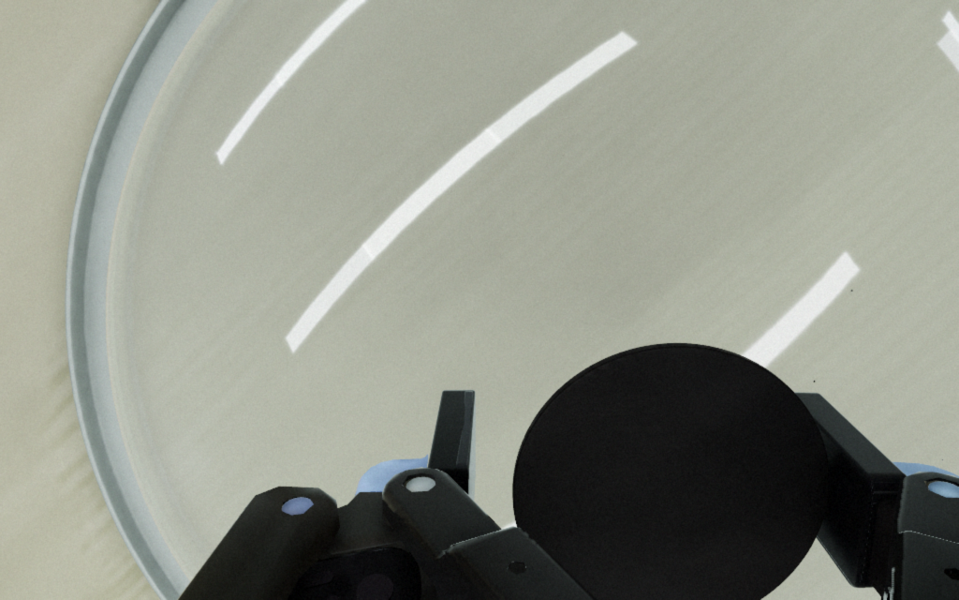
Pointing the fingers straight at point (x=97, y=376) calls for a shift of 5 inches to the left and 0 inches up.
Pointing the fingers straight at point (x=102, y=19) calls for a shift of 5 inches to the left and 3 inches up.
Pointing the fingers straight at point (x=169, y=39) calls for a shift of 4 inches to the left and 3 inches up.
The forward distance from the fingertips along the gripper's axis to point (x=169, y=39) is 1 inch.
